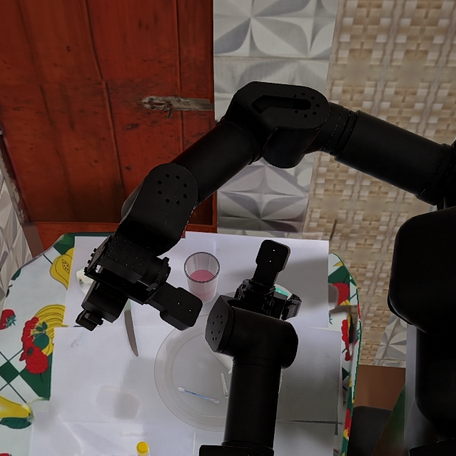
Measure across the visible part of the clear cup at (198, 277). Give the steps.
Actual span ≈ 6.1 cm
Edge pixels: (186, 277), (218, 277)
Span in the image = 218 − 186 = 32 px
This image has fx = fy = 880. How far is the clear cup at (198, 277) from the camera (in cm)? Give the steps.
Depth = focal length × actual span / span in the image = 880 × 6.1 / 32 = 167.8 cm
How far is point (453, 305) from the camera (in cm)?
105.3
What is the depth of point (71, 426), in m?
1.64
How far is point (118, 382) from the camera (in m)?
1.68
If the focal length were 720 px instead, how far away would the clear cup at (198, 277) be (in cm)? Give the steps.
Depth = focal length × actual span / span in the image = 720 × 6.1 / 32 = 137.2 cm
